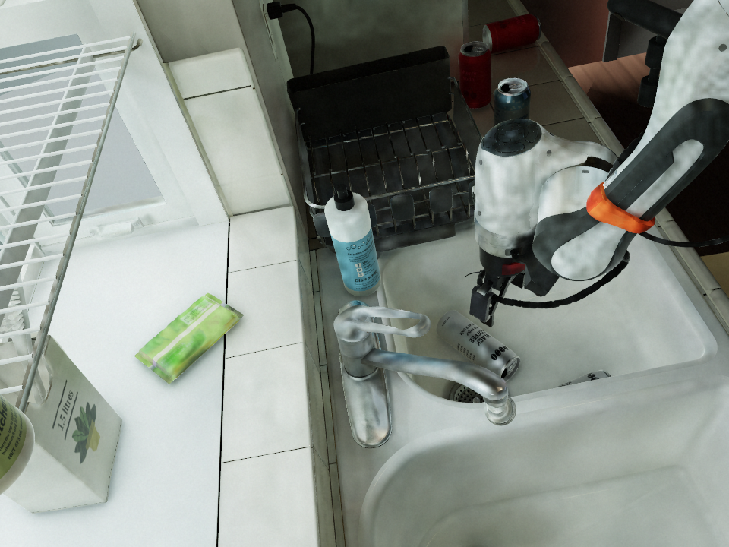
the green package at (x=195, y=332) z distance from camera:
33 inches
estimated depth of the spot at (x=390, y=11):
47 inches
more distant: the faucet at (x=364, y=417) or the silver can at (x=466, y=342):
the silver can
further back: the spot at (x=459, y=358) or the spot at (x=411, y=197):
the spot at (x=459, y=358)
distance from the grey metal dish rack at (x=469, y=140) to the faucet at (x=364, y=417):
21 inches
